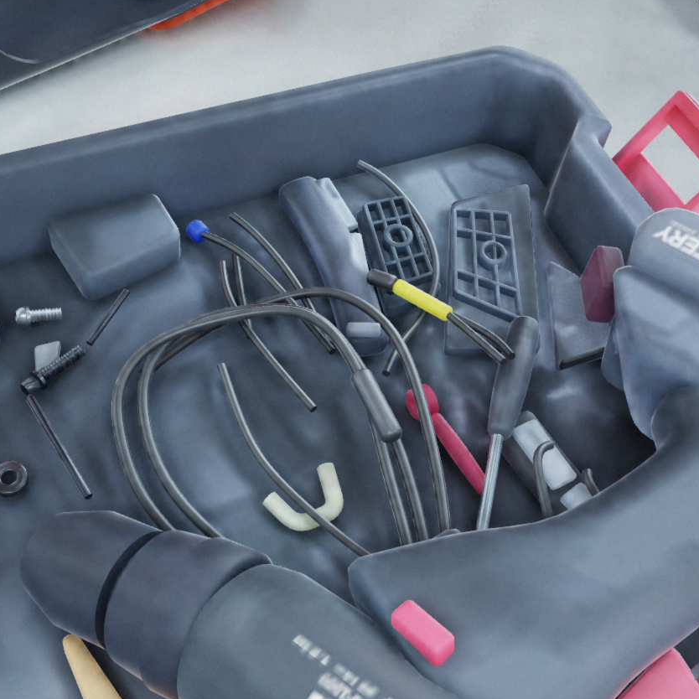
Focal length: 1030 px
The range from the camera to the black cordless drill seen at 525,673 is 247 millimetres.
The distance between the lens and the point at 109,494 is 339 millimetres.
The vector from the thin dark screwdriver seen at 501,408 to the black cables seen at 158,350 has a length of 119 millimetres.
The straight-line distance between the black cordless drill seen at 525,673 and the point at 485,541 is 35 millimetres.
